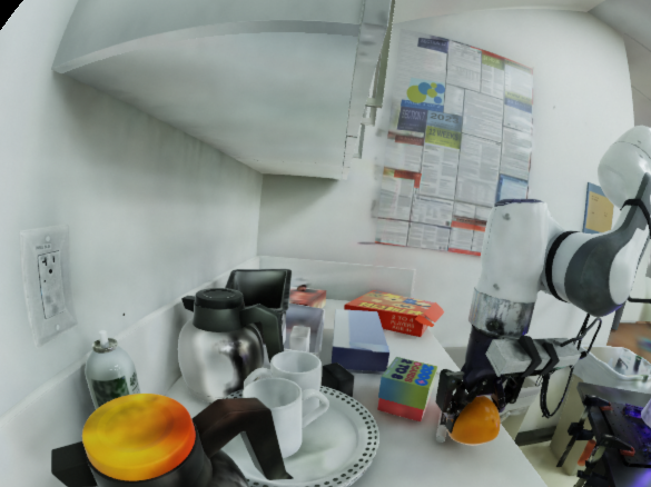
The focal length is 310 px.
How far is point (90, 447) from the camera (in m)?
0.119
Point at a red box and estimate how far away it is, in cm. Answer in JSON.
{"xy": [388, 306], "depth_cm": 101.1}
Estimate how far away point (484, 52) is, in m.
1.062
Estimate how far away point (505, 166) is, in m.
1.189
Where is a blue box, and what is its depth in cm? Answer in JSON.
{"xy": [364, 347], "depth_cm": 65.1}
